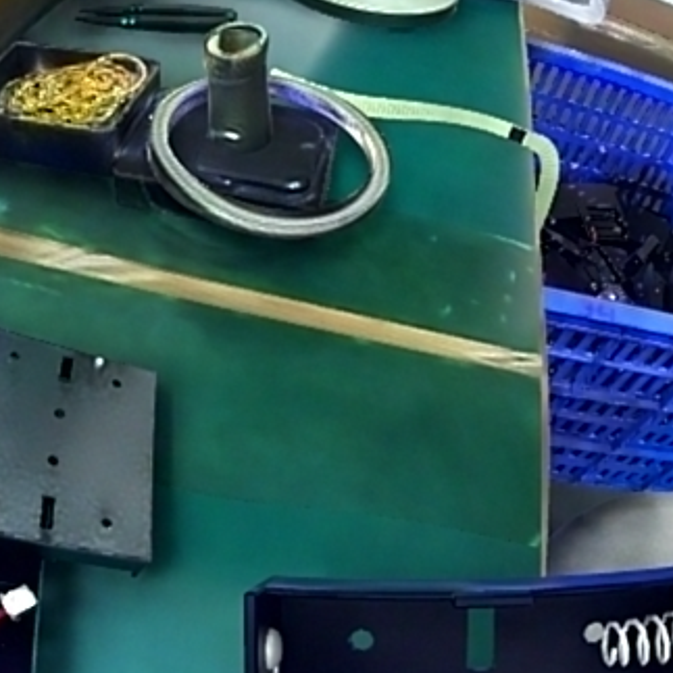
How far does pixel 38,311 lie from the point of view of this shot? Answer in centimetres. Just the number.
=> 22.2
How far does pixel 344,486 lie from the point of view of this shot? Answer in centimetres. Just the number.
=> 20.3
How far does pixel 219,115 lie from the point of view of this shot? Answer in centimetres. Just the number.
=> 24.3
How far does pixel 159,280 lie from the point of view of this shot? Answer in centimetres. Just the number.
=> 23.8
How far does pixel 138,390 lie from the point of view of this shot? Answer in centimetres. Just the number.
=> 19.2
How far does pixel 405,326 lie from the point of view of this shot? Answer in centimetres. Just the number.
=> 24.3
